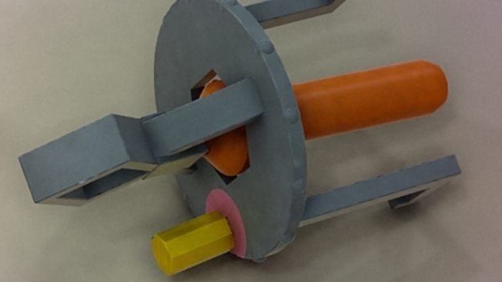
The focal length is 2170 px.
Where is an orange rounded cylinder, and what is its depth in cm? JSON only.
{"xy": [321, 118], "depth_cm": 51.4}
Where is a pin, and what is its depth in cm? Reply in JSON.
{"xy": [211, 243], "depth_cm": 51.2}
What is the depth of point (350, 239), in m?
0.526
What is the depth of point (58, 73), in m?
0.570
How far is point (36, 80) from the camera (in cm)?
56.8
